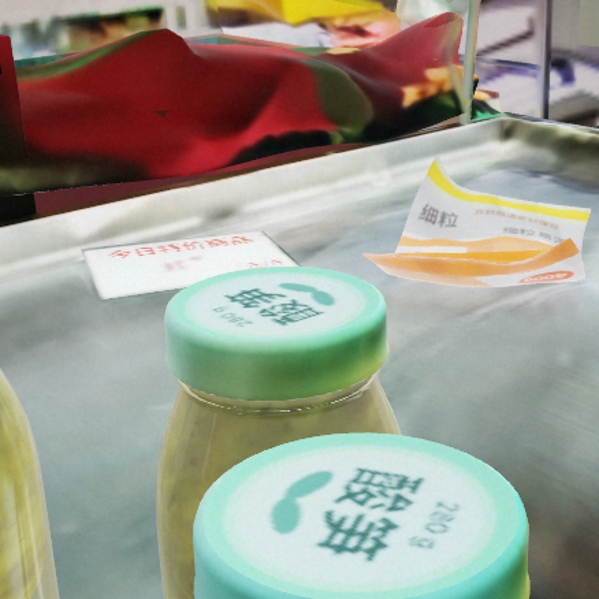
(1) Does the camera see pixel (276, 250) from a shorter distance than pixel (378, 89)? Reply YES or NO.
Solution: YES.
(2) which one closer to camera, pixel (514, 248) or pixel (279, 493)?
Solution: pixel (279, 493)
(3) Please estimate how far pixel (96, 51) lies from pixel (276, 250). (Unit: inches)
Solution: 9.0
(4) Which sits closer to the camera, pixel (265, 95) or pixel (498, 242), in this frame?
Solution: pixel (498, 242)
(5) Checking: how far is pixel (96, 51) from my camera right now? (Unit: inches)
Solution: 34.1
(6) Kindly provide the distance between pixel (514, 248) and pixel (378, 89). (Unit: inches)
Solution: 12.4
(7) Estimate the distance that separates pixel (279, 493) and pixel (498, 242). (Unit: inches)
Solution: 22.8
